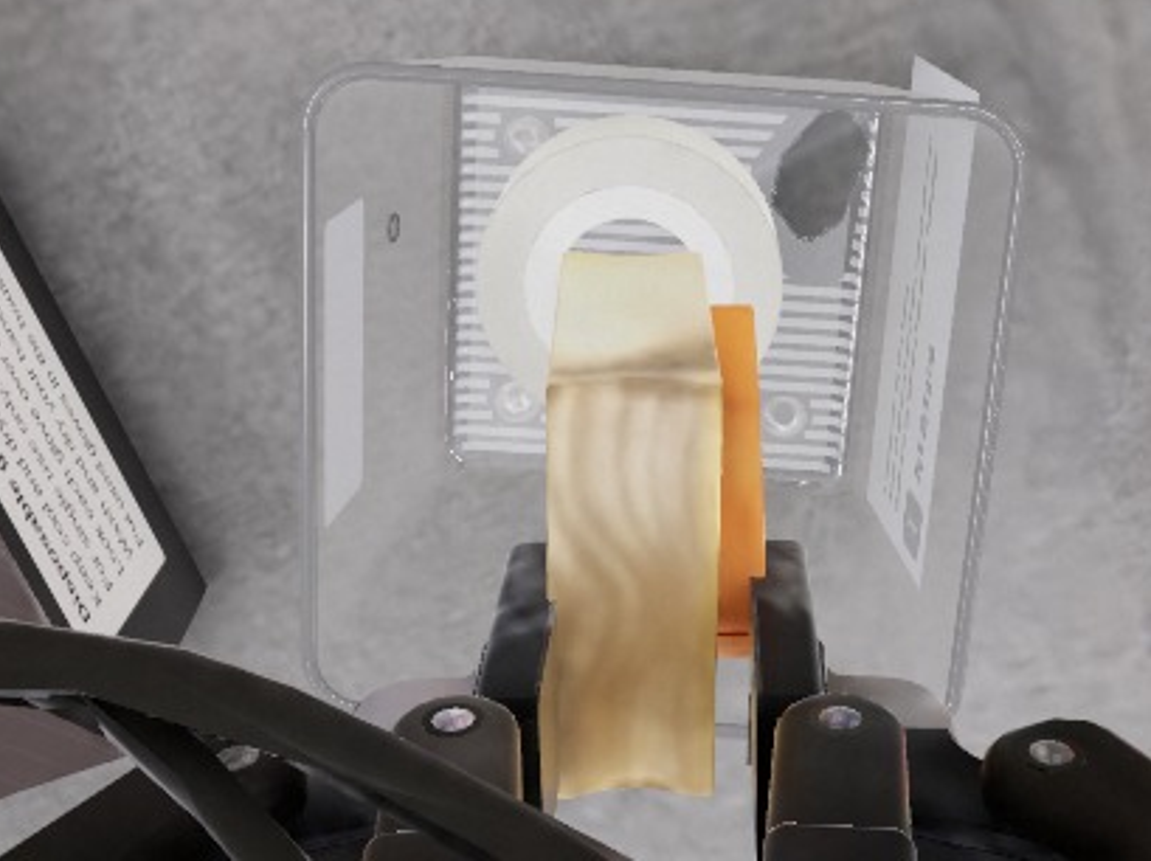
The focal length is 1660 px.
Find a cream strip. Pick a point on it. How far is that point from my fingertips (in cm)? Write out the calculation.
Where the fingertips would meet: at (657, 622), depth: about 20.0 cm
Cream strip: at (648, 395), depth: about 17.6 cm
Ahead = object depth - fingertip depth = 17.6 - 20.0 = -2.4 cm
Right of the fingertips: about 0.0 cm
Down from the fingertips: about -2.8 cm
Distance = sqrt(ahead^2 + right^2 + down^2) = sqrt((-2.4)^2 + 0.0^2 + (-2.8)^2) = 3.7 cm
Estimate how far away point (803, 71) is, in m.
0.300
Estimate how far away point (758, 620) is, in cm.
17.6
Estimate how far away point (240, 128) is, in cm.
30.4
